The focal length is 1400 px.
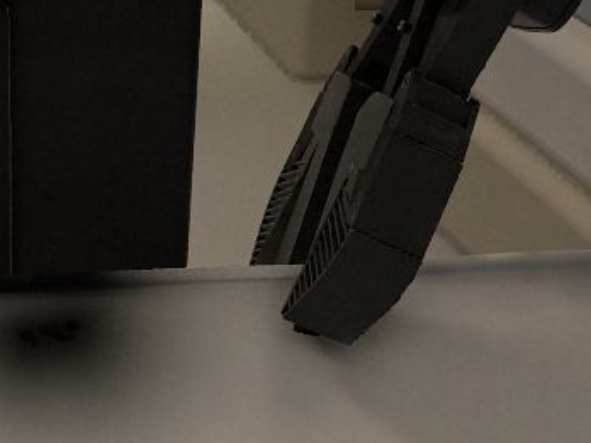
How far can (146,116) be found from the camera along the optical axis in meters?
1.113

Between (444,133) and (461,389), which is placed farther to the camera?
(461,389)

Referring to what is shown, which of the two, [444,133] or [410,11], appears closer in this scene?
[444,133]

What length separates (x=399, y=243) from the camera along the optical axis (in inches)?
17.02

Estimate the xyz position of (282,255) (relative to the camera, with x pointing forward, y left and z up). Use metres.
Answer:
(0.496, 0.005, -0.012)

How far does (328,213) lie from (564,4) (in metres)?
0.101

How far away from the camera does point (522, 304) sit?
0.486 metres

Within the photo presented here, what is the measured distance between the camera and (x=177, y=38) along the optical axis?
1091 millimetres

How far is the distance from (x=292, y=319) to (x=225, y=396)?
0.107ft

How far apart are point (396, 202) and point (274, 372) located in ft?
0.231

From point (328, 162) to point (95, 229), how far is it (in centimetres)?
68.6

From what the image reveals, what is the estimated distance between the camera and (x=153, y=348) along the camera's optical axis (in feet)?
1.470

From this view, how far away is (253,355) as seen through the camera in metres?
0.454

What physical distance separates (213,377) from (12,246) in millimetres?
708

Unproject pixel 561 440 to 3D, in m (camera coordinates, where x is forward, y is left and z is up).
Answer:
(0.461, -0.088, -0.072)

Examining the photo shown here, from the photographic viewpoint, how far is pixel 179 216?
1167 millimetres

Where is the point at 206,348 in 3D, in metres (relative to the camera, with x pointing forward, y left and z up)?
(0.452, 0.029, -0.041)

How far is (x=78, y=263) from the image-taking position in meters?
1.153

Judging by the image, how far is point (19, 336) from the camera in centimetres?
44.4

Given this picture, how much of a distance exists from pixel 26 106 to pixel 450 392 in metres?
0.679
